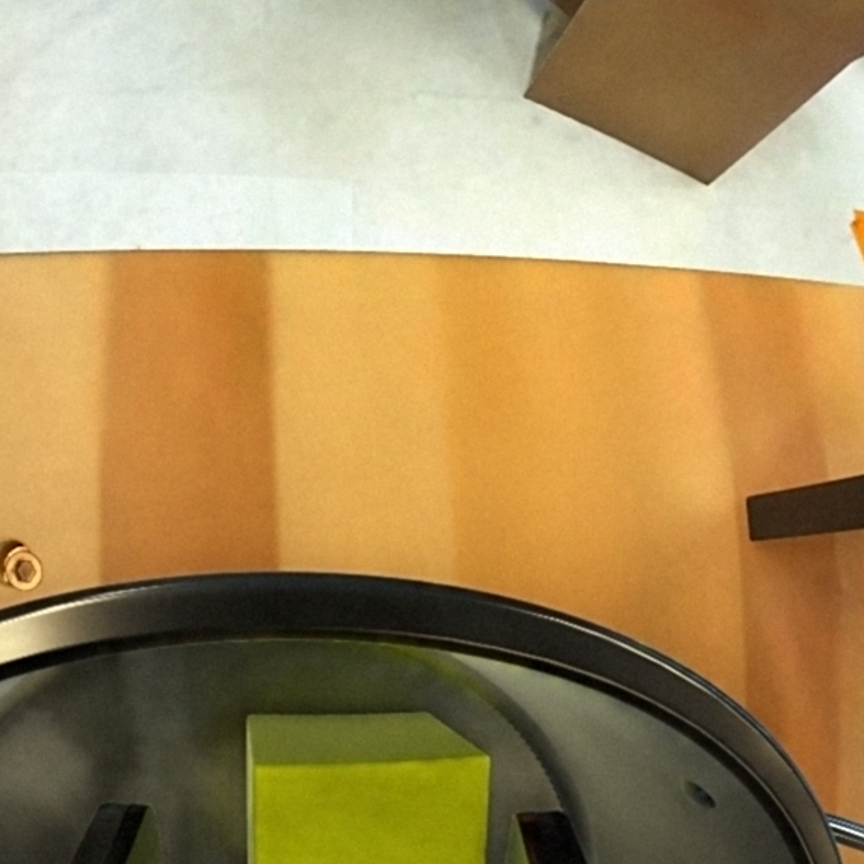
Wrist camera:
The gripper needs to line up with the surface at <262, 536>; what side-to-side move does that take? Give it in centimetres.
About 1.2 cm to the left, I think.

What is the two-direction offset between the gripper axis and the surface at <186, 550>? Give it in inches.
Go 0.9 in to the left and 1.2 in up.

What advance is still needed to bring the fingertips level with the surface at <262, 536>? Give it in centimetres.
The surface at <262, 536> is 3.6 cm ahead.

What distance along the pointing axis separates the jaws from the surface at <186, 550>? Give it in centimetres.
That'd be 3.3 cm.

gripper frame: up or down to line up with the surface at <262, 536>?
To aim directly at the surface at <262, 536>, the end effector must shift, in its own frame, up.

